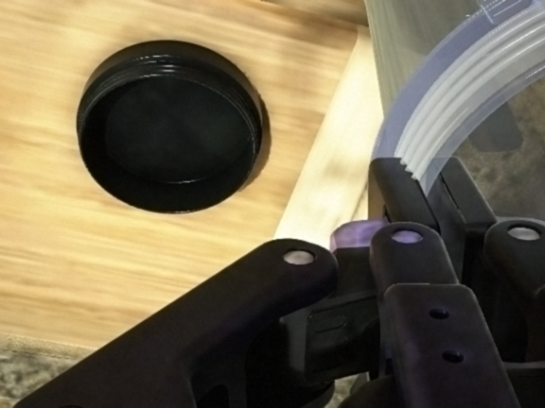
Work out how far the black round lid near (153, 150) is from the camera's viewpoint. I need it in inches. Use a full sentence.

Seen from the camera, the black round lid near (153, 150) lies at a depth of 16.7 in.

Work out how far the spot at (81, 32) is from the camera's viewpoint. I need it in inches. Use a full sentence.

Seen from the camera, the spot at (81, 32) lies at a depth of 14.9 in.

Work out how far the spot at (141, 230) is from the camera's viewpoint. I need it in inches. Use a full sentence.

Seen from the camera, the spot at (141, 230) lies at a depth of 18.5 in.

